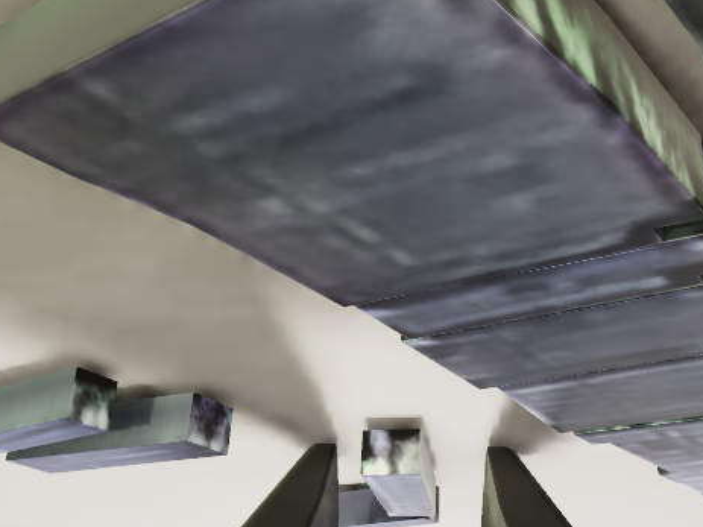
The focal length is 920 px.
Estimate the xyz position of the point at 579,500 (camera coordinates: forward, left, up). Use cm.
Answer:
(13.9, -3.5, -3.6)

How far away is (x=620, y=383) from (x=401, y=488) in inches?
1.71

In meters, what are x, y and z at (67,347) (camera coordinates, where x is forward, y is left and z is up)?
(0.087, 0.026, -0.008)

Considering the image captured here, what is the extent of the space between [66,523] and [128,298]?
112 mm

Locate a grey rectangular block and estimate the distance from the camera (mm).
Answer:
(694, 324), 59 mm

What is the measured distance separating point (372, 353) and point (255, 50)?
5.2cm

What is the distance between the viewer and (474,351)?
6.5cm

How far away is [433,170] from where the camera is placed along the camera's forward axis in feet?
0.142

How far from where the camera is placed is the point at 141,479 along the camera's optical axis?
137mm

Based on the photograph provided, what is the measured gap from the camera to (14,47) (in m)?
0.042

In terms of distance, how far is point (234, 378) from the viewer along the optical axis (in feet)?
0.306

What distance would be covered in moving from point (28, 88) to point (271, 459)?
0.294 feet

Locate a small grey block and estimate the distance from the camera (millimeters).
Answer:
(407, 457), 102 millimeters

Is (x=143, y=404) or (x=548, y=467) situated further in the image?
(x=548, y=467)

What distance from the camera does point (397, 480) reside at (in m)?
0.104

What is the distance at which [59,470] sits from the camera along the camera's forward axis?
0.347ft

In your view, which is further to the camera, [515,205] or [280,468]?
[280,468]

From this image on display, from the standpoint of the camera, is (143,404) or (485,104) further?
(143,404)

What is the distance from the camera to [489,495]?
104 millimetres
